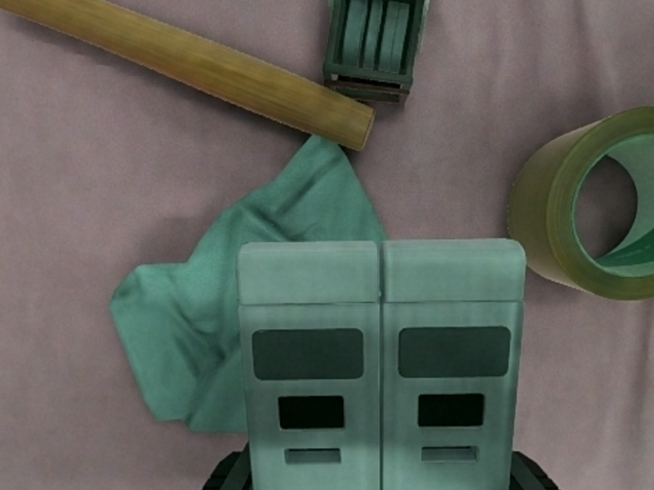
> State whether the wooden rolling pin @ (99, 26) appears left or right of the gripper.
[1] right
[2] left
[2]
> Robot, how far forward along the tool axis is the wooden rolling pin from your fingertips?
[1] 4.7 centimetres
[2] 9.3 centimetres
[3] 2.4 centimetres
[2]
